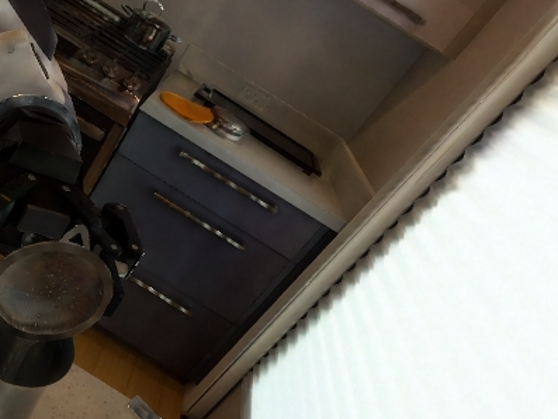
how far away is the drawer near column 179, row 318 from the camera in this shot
1.80 m.
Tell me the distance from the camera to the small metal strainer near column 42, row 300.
0.30 m.
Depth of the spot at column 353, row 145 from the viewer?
2.17 m.
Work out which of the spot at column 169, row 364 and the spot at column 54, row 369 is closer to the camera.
The spot at column 54, row 369.
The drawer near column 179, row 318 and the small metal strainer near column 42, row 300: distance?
1.55 m.
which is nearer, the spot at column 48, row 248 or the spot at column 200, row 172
The spot at column 48, row 248.
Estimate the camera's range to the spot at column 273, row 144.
1.85 m.
